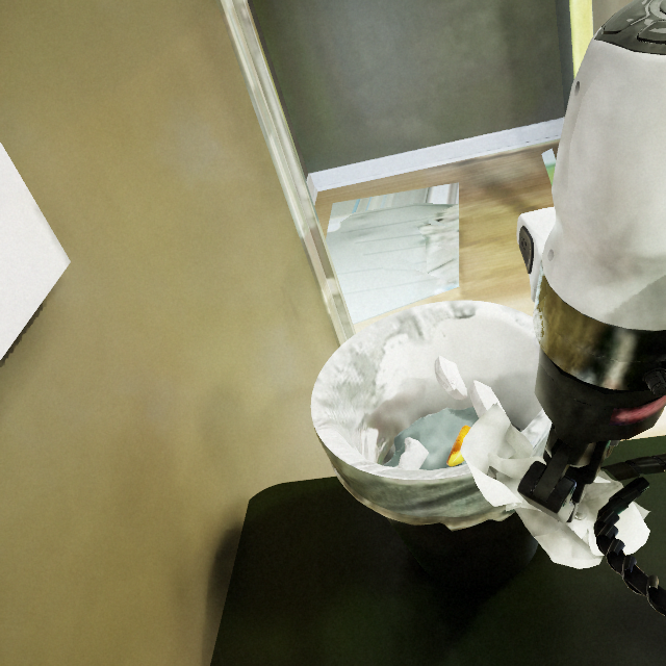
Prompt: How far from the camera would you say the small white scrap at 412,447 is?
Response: Approximately 73.1 centimetres.

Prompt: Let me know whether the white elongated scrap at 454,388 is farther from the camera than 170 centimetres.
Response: Nope.

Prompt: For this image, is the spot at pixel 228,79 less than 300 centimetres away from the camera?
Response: Yep.

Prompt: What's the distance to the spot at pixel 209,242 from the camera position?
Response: Approximately 109.2 centimetres.

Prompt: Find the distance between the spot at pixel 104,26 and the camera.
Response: Approximately 87.9 centimetres.

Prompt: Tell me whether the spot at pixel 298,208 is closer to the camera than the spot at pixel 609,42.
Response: Nope.

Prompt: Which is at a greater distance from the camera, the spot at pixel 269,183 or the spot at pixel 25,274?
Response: The spot at pixel 269,183.

